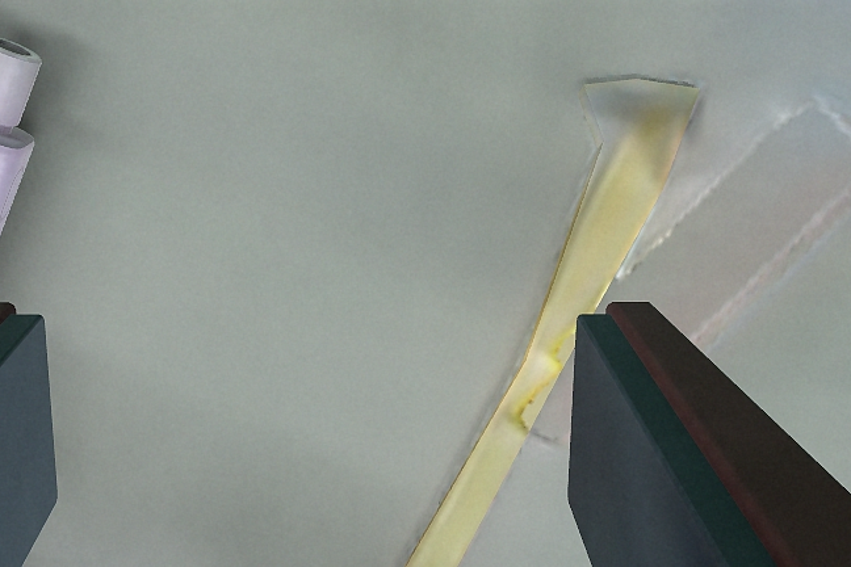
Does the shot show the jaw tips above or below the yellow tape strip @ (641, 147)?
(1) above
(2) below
2
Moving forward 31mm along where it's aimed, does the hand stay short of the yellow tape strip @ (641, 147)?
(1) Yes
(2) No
1
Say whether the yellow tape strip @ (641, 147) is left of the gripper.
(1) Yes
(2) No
2
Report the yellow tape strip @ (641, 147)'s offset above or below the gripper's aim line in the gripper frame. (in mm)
up 15mm
